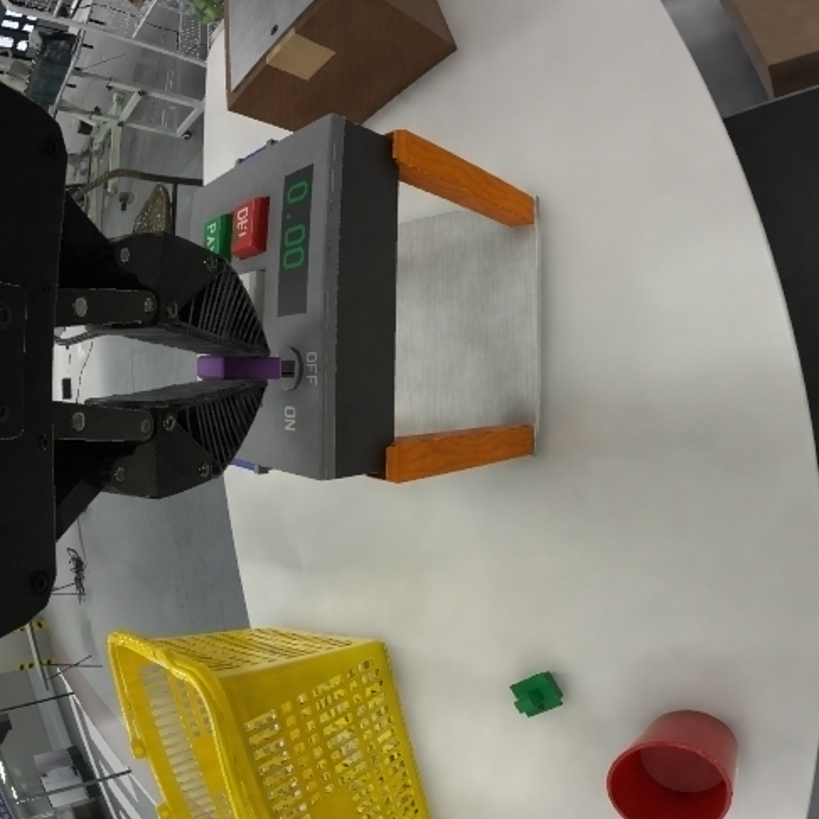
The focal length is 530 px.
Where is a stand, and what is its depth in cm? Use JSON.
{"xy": [445, 302], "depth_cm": 37.5}
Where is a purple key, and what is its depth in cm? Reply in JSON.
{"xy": [265, 371], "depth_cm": 19.7}
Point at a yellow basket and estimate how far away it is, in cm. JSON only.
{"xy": [299, 663], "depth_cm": 35.4}
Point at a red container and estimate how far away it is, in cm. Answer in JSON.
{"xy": [695, 757], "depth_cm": 24.7}
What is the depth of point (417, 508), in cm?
40.5
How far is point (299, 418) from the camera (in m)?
0.22
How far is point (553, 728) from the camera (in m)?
0.32
